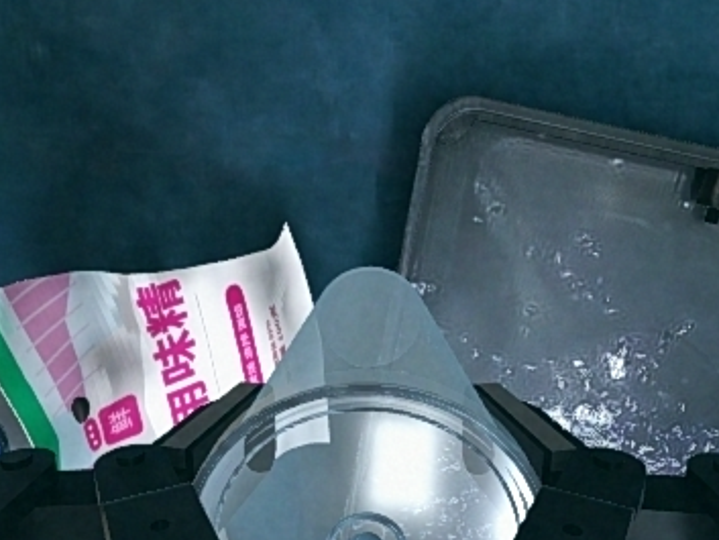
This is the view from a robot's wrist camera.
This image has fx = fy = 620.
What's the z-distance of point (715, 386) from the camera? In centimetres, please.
Somewhere near 32 centimeters.
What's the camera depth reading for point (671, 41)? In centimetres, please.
The depth is 29 centimeters.
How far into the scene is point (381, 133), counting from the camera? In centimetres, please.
Maybe 30 centimeters.
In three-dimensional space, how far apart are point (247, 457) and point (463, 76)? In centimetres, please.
I'd say 24 centimeters.
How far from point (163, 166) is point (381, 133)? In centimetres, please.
They're about 11 centimeters apart.
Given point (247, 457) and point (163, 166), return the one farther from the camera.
That's point (163, 166).
